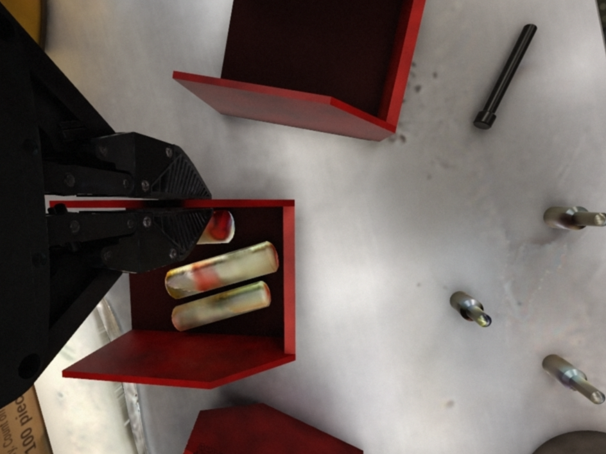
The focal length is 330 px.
how far between the small tube near 260,295 and the long dark bolt near 529,31
Roughly is fine. Reply in plain English. roughly 10 in
In this image, is the spot at pixel 53,239 over 9 in away from the camera? Return a boolean. False
How far into the scene is the long dark bolt near 529,31, counting from the camera? Roughly is fine. Reply in plain English. I'd say 9 in.
What's the camera depth reading for the spot at pixel 353,386? Roughly is fine. Reply in plain English. Roughly 10 in.
Depth to the stepped metal cylinder near 461,305, please. Roughly is fine. Reply in plain English. 9 in, roughly.
I need the actual distance from the pale cylinder near 249,267 to the stepped metal cylinder near 461,305, not the on-screen one. Roughly is fine. Reply in plain English. About 6 in, straight-line.
